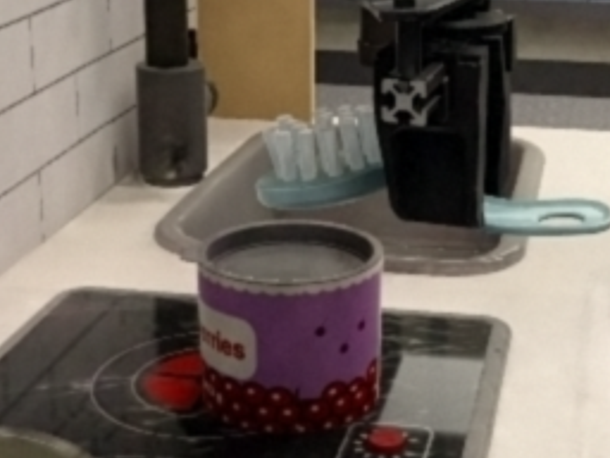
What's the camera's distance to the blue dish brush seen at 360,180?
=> The camera is 35.6 cm from the blue dish brush seen at 360,180.
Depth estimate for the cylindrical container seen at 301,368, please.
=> Roughly 45.6 cm.
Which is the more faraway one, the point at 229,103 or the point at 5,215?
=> The point at 229,103 is the farther one.
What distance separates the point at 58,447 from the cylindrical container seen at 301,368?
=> Around 9.1 cm.
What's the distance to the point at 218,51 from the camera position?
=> 88.1 cm or so.
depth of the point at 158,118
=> Approximately 73.4 cm.
